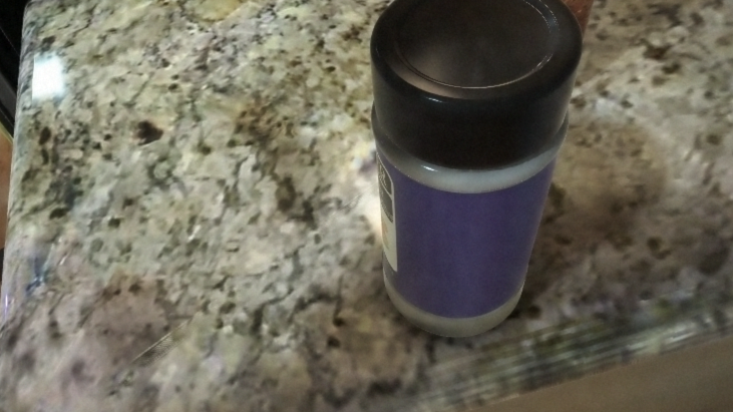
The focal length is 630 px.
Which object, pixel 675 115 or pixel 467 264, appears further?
pixel 675 115

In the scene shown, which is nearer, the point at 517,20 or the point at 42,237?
the point at 517,20

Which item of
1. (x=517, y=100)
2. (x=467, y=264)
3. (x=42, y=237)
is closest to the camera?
(x=517, y=100)

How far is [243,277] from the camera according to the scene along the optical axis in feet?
0.76

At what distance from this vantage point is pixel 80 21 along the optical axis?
33.1cm

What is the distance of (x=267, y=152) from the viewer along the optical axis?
0.27m

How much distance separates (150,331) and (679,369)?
1.242 feet

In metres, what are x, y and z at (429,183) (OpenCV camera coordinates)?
(0.014, -0.005, 0.147)

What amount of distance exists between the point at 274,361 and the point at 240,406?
0.060 ft

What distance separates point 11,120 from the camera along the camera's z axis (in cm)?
42.3

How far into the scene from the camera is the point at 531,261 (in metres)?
0.23

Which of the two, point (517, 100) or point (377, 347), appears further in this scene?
point (377, 347)

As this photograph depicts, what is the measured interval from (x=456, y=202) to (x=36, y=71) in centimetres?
25.9

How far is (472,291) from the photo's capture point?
0.19 meters

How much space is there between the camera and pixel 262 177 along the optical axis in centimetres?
25.8

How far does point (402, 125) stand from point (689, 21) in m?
0.21

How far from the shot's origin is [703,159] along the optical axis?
249 mm

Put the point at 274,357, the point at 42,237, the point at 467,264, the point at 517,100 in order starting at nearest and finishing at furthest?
1. the point at 517,100
2. the point at 467,264
3. the point at 274,357
4. the point at 42,237

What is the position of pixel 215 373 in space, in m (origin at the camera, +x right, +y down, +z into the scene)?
(-0.052, 0.057, 0.211)

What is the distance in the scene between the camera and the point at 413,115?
0.435ft

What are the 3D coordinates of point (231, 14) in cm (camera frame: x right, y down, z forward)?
(-7.2, -10.1, 32.3)

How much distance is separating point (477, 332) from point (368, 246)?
2.01 inches
